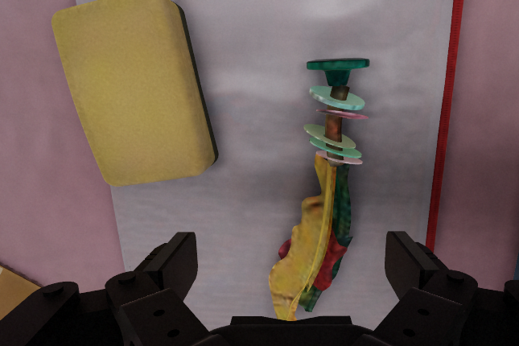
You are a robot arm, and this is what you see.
Estimate the sideways and vertical offset of the yellow sponge from the gripper's line of sight. 0.086 m to the left, then 0.062 m up
what sideways move puts the gripper in line with the curved colorful toy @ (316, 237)? 0.017 m to the right
How far forward, along the gripper's axis, is the curved colorful toy from the tips of the jaws? about 0.063 m
